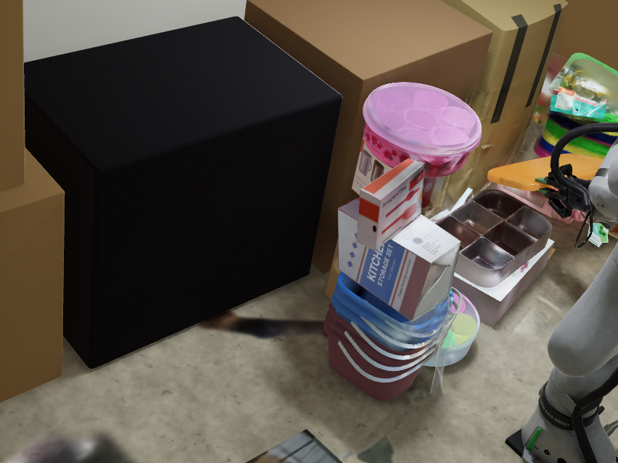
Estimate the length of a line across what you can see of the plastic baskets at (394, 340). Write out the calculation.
Physical size ≈ 26.4 cm
Endpoints: (324, 331), (448, 347)
Size in the image = sqrt((448 - 324)^2 + (347 - 331)^2) = 125 px
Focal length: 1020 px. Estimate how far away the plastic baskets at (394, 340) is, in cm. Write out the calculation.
Distance from the camera = focal length * physical size / size in the image = 1020 * 26.4 / 125 = 215.4 cm
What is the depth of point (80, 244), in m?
1.969
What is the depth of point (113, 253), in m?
1.969
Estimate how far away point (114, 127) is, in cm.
194.9
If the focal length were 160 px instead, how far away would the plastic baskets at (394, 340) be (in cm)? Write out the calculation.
Distance from the camera = focal length * physical size / size in the image = 160 * 26.4 / 125 = 33.8 cm
